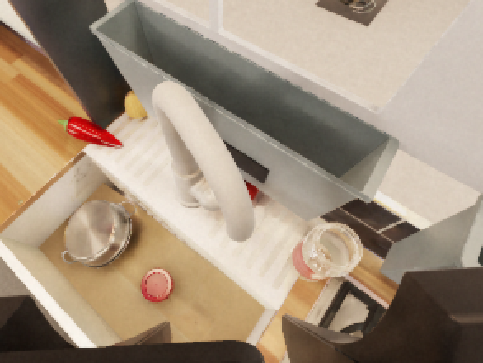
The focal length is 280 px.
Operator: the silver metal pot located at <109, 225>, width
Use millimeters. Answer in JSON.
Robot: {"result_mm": 97}
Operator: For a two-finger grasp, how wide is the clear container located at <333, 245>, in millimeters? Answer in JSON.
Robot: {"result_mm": 43}
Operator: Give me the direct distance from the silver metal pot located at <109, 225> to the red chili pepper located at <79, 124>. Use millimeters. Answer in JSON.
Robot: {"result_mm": 144}
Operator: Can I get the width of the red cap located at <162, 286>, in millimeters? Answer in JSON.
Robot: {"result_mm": 46}
